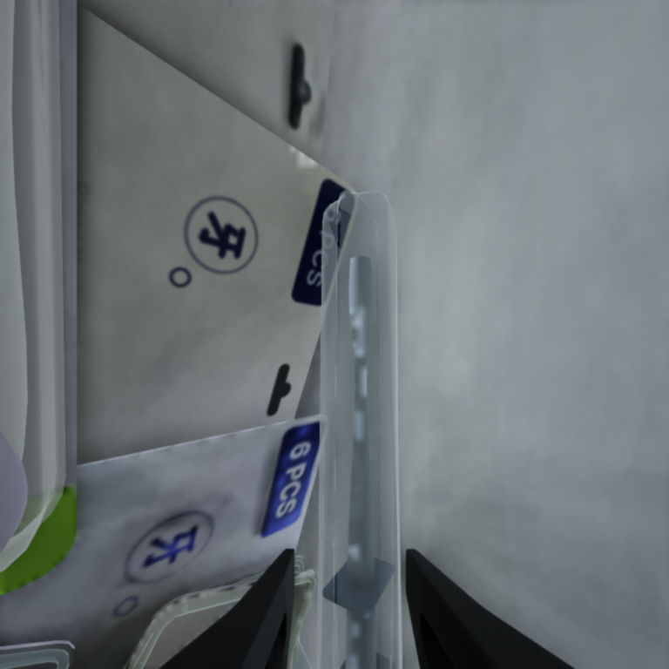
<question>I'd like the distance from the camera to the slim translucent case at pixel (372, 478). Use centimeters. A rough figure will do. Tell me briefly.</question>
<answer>It's 9cm away.</answer>
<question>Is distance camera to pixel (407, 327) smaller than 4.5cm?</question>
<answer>No.</answer>
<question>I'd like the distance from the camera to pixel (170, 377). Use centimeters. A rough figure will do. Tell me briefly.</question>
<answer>9cm.</answer>
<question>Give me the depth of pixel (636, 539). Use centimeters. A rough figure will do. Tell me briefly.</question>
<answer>Close to 6cm.</answer>
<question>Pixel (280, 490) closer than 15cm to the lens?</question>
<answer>Yes.</answer>
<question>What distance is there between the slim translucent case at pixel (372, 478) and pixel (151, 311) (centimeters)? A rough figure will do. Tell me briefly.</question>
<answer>They're about 8cm apart.</answer>
